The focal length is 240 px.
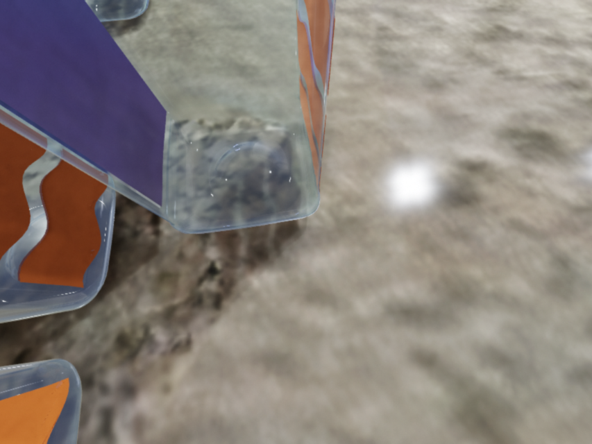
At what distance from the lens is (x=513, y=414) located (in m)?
0.078

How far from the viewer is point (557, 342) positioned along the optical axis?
0.276 ft

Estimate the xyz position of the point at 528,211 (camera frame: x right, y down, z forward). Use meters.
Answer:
(0.106, -0.005, 0.101)

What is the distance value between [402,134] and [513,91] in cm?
7.1

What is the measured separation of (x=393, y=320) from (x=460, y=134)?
0.324 ft

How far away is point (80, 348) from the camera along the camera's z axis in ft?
0.310

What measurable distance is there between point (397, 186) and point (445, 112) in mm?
54

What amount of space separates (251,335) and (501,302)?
3.93 inches

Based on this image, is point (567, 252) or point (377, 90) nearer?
point (567, 252)

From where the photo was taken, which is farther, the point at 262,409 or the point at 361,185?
the point at 361,185

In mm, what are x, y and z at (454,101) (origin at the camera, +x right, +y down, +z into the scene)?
(87, -65, 124)

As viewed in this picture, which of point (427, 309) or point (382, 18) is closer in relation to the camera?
point (427, 309)

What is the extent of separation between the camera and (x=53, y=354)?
0.310 ft

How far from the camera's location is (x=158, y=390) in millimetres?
88

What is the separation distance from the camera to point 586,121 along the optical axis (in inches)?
4.53

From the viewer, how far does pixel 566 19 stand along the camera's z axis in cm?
14.1

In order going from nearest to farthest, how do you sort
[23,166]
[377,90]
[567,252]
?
[23,166] → [567,252] → [377,90]

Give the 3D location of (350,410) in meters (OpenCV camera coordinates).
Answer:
(0.020, 0.066, 0.082)

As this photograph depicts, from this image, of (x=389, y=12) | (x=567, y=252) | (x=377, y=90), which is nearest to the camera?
(x=567, y=252)

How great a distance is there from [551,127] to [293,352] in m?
0.167

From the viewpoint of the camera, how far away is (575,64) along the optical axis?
0.128 meters

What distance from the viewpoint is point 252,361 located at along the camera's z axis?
89 mm

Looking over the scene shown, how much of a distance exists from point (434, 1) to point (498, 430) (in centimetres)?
23.1
